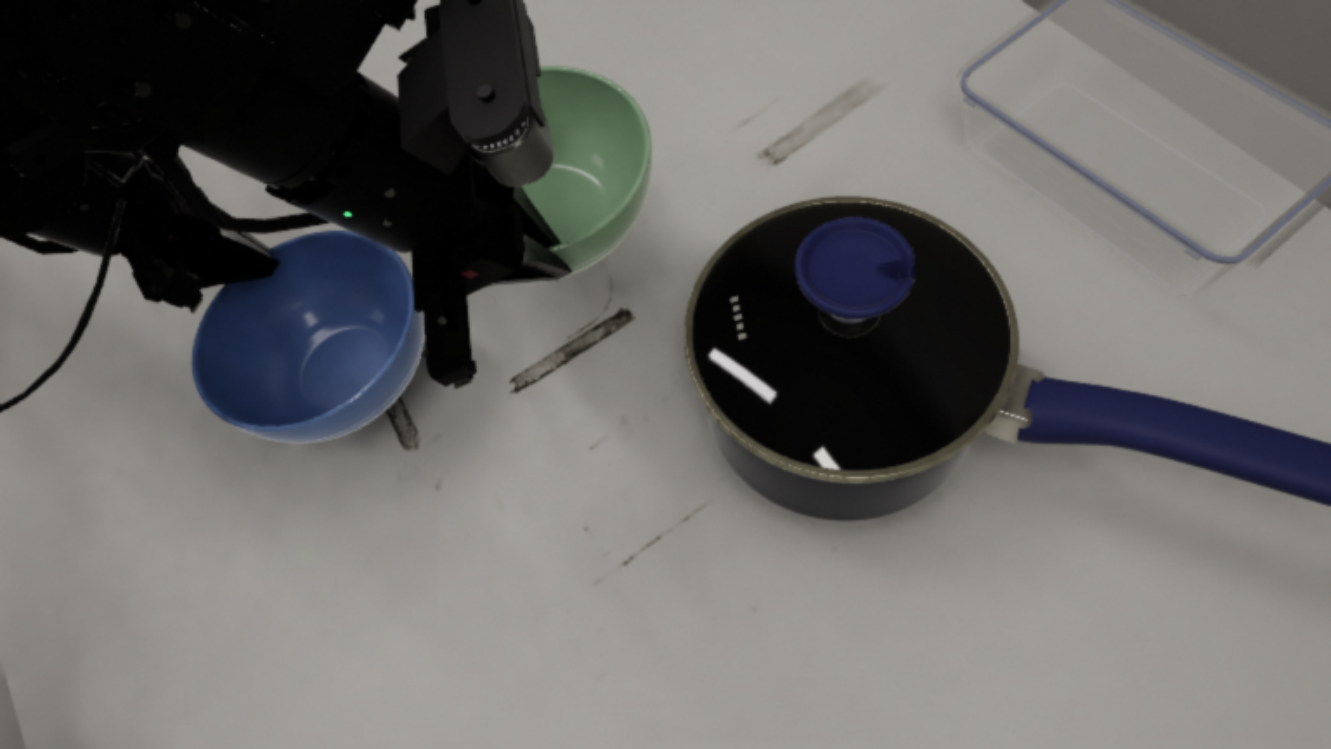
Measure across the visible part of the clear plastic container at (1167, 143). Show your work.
Physical span: about 20.8 cm
Opposite edges: (1007, 29), (1293, 233)
Apparent span = sqrt((1293 - 1007)^2 + (233 - 29)^2) = 351 px
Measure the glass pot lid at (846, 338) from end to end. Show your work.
Physical span: about 16.7 cm
Opposite edges: (682, 338), (1018, 338)
Apparent span = 1018 - 682 = 336 px
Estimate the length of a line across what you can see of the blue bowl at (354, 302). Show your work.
Physical span: about 13.4 cm
Opposite edges: (218, 417), (406, 266)
Apparent span = sqrt((406 - 218)^2 + (417 - 266)^2) = 241 px
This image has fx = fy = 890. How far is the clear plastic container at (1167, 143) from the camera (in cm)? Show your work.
Distance from the camera = focal length * physical span / apparent span = 890 * 20.8 / 351 = 52.7 cm
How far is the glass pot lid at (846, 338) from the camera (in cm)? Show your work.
Distance from the camera = focal length * physical span / apparent span = 890 * 16.7 / 336 = 44.2 cm
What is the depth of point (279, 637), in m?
0.500
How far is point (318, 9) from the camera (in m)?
0.281
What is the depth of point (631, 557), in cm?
49.9
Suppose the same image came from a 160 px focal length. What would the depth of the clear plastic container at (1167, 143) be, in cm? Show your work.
Distance from the camera = focal length * physical span / apparent span = 160 * 20.8 / 351 = 9.5 cm
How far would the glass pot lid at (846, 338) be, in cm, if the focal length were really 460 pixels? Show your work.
Distance from the camera = focal length * physical span / apparent span = 460 * 16.7 / 336 = 22.9 cm
